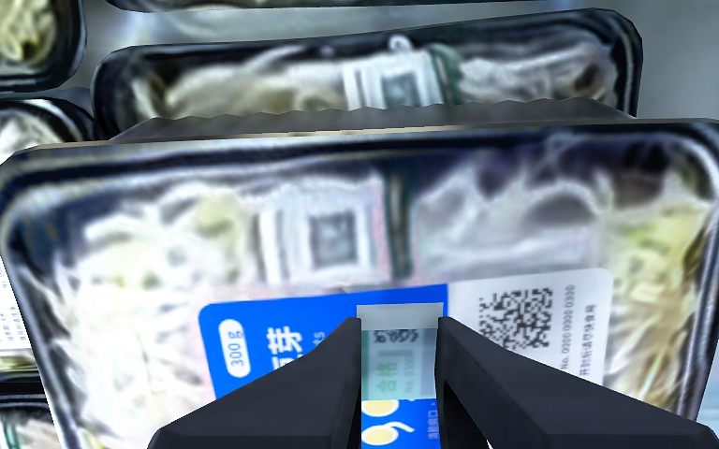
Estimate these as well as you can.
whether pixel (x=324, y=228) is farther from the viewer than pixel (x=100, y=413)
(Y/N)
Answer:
N
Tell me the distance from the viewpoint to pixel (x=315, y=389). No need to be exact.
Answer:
9 cm
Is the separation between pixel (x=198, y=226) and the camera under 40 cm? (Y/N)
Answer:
Y
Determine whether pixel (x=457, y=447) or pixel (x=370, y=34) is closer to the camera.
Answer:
pixel (x=457, y=447)
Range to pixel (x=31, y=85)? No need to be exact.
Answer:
23 cm
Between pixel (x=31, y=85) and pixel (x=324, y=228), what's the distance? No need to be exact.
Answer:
12 cm
